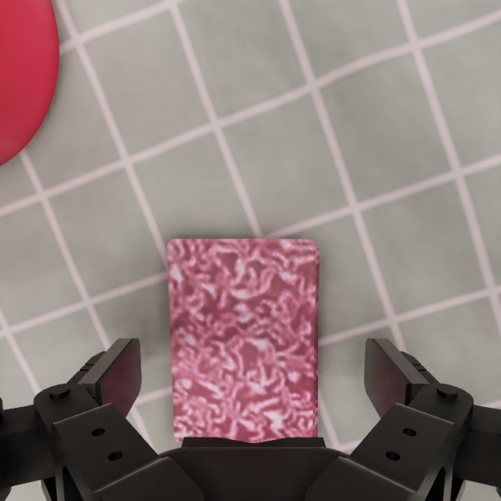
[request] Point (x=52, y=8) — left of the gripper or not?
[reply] Yes
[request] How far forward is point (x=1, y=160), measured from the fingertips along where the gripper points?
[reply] 0.8 cm
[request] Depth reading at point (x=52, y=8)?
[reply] 14.0 cm
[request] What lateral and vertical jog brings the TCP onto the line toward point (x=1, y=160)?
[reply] 9.7 cm left; 7.6 cm up
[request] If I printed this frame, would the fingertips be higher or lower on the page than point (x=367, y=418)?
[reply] Higher
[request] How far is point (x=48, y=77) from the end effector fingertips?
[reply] 13.0 cm
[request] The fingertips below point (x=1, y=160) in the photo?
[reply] Yes
